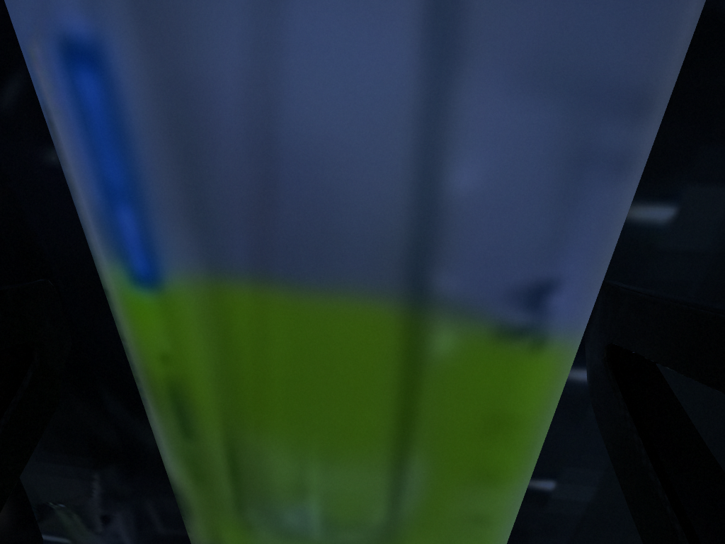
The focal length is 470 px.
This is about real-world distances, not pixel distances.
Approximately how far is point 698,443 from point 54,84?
0.340ft

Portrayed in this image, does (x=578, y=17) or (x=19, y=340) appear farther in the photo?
(x=19, y=340)

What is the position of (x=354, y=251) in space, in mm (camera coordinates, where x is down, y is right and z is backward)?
(-3, -1, -68)

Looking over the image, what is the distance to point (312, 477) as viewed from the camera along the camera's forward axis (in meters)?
0.101

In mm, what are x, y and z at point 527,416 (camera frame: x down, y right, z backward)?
(23, 27, -77)

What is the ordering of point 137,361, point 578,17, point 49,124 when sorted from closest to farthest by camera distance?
1. point 578,17
2. point 49,124
3. point 137,361

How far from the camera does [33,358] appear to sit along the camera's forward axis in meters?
0.078

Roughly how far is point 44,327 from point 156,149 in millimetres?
39

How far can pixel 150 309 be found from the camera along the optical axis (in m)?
0.085

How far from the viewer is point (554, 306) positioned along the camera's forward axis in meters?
0.065

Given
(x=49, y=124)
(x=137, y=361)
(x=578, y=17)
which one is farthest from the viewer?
(x=137, y=361)

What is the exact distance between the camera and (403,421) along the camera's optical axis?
85 mm

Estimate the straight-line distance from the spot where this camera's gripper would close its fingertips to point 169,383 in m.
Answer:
0.036

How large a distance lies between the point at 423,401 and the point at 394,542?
0.155ft

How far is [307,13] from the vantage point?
2.06 inches

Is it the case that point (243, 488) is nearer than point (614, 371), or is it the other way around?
point (614, 371)

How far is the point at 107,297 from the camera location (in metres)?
0.085

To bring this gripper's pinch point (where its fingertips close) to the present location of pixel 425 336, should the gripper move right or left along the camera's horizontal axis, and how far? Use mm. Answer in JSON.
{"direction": "right", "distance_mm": 17}

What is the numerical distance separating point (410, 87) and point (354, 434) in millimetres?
63

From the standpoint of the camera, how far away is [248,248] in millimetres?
72

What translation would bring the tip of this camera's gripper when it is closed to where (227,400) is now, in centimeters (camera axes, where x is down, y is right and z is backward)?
(1.8, -1.9, -0.8)

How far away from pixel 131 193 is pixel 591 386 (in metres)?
0.081

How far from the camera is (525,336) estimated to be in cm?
6.9

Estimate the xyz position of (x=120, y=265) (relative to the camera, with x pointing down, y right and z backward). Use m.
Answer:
(-0.001, -0.041, -0.080)

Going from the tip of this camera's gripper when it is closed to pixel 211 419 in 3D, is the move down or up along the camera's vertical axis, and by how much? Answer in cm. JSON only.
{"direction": "down", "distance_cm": 2.3}

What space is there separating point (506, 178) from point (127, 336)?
0.074 meters
